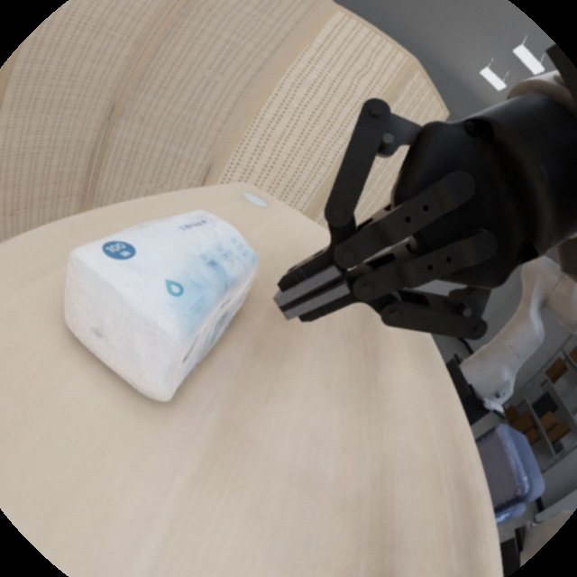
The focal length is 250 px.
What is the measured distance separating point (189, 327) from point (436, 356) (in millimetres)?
554

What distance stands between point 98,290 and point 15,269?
0.13 meters

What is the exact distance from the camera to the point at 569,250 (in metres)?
0.12

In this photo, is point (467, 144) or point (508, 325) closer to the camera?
point (467, 144)

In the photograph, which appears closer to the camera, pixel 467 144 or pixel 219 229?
pixel 467 144

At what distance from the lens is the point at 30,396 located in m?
0.08

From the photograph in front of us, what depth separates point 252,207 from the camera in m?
0.59

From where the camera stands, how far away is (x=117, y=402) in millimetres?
122

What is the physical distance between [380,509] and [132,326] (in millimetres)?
234

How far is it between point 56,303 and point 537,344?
823 mm

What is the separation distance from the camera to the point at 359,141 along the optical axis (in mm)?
86

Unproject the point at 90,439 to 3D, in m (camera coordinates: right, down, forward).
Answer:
(-0.114, 0.087, 0.093)

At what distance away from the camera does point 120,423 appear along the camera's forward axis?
4.44 inches

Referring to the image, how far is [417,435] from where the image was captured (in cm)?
24.5

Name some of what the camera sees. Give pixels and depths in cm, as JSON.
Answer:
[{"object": "white tissue packet", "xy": [160, 326], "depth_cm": 11.3}]

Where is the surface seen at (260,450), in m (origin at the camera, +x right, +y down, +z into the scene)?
(-0.020, 0.115, 0.152)

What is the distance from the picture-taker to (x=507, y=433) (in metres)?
0.33

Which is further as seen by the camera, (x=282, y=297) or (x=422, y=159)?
(x=282, y=297)
